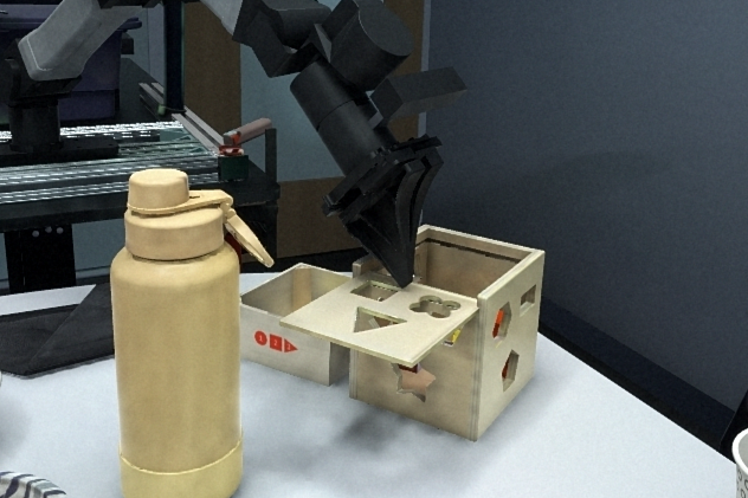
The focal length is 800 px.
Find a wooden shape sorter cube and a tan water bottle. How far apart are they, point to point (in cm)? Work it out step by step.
Wooden shape sorter cube: at (445, 280), depth ≈ 85.3 cm
Tan water bottle: at (160, 437), depth ≈ 57.7 cm
Difference in the image plane ≈ 22.1 cm
Depth difference = 85.3 - 57.7 = 27.6 cm
Straight-line distance = sqrt(difference in the image plane^2 + depth difference^2) = sqrt(22.1^2 + 27.6^2) = 35.4 cm
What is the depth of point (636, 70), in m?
2.188
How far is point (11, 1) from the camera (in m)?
1.367
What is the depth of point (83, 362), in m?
0.817
